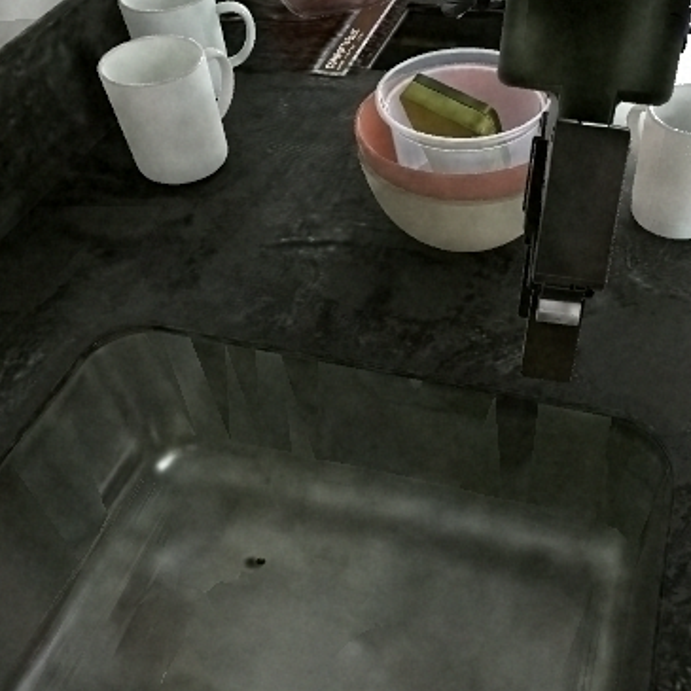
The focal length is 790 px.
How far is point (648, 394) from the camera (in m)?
0.49
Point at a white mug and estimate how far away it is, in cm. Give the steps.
Pixel: (161, 106)
Edges: (150, 36), (209, 175)
Size in the image = sqrt((209 - 150)^2 + (175 - 36)^2) = 151 px
True size ≈ 11.3 cm
Depth = focal length * true size / size in the image = 790 * 11.3 / 151 = 59.1 cm
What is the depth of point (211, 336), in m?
0.53
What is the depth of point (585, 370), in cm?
50.7
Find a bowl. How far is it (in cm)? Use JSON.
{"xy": [377, 141], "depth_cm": 56.9}
